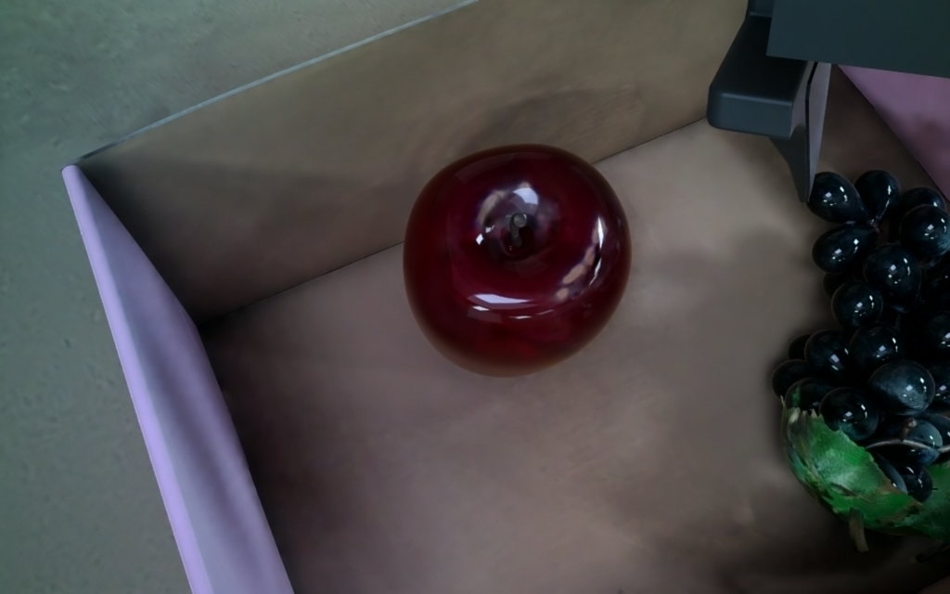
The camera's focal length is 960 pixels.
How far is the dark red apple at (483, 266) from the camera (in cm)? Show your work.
Real size ≈ 7.5 cm
Opposite edges: (404, 282), (630, 237)
Apparent size = √((630 − 404)² + (282 − 237)²) = 230 px
Distance = focal length × real size ÷ apparent size = 960 × 7.5 ÷ 230 = 31.3 cm
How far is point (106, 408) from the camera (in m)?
0.368
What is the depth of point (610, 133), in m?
0.390
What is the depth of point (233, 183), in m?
0.317
